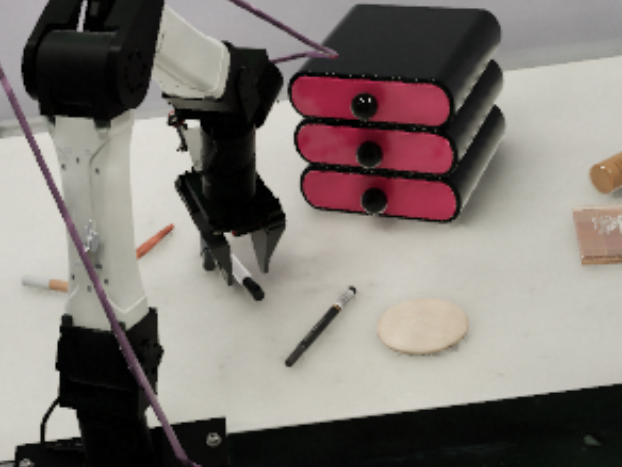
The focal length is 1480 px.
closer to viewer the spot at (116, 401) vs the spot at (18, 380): The spot at (116, 401).
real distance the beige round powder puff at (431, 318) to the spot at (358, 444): 0.20 meters.
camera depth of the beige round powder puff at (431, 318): 1.54 meters.
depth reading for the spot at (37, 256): 1.75 meters.
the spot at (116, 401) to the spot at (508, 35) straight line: 0.95 meters.
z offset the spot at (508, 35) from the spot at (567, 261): 0.43 meters.
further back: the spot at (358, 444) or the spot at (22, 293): The spot at (22, 293).
